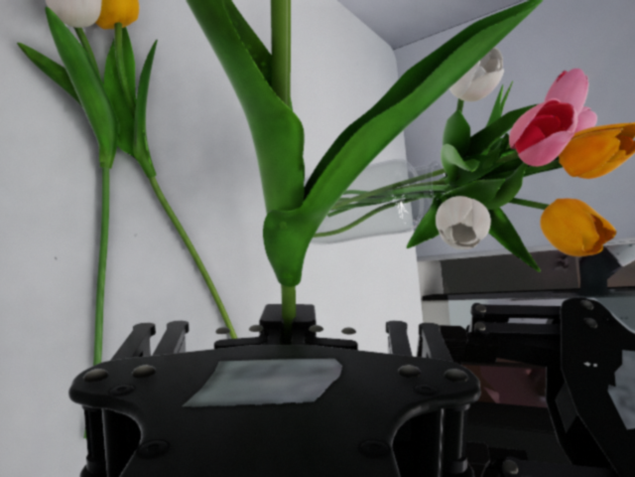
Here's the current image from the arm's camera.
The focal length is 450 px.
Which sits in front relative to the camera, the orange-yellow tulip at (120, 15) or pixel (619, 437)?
That would be pixel (619, 437).
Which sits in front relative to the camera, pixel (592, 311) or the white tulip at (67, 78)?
That would be pixel (592, 311).
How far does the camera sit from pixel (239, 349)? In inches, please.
I'd estimate 4.5 inches.
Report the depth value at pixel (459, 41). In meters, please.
About 0.102 meters.
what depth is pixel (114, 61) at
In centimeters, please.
About 34.4 centimeters.
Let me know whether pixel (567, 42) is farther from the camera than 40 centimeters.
Yes
